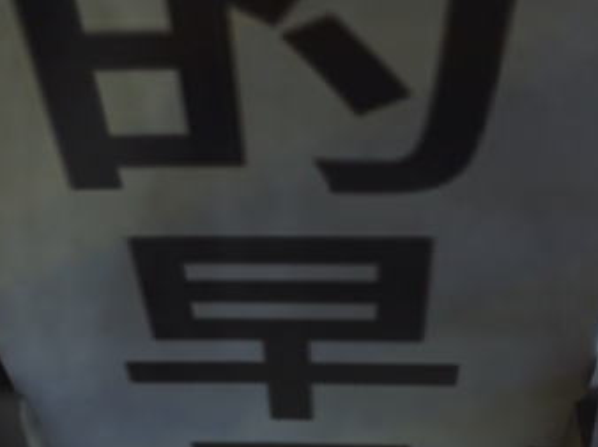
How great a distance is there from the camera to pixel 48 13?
0.03 meters

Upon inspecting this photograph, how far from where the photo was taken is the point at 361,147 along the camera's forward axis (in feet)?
0.10

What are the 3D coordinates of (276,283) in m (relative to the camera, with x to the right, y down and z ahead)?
(-0.001, 0.003, 0.035)

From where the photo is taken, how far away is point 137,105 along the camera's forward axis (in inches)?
1.13

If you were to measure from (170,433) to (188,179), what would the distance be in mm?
21

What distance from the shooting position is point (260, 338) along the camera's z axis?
0.04 m

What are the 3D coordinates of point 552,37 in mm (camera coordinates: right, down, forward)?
(10, -7, 26)

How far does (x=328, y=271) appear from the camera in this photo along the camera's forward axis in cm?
3.4

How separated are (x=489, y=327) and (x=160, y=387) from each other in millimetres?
20

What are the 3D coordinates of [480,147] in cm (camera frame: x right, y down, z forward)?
(0.8, -0.3, 2.9)

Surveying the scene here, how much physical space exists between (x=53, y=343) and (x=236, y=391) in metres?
0.01

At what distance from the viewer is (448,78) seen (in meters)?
0.03

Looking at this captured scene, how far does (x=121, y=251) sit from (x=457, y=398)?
2.2cm

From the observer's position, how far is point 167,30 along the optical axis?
0.03 meters

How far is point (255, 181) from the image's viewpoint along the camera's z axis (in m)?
0.03

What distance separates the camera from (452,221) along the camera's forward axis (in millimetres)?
32
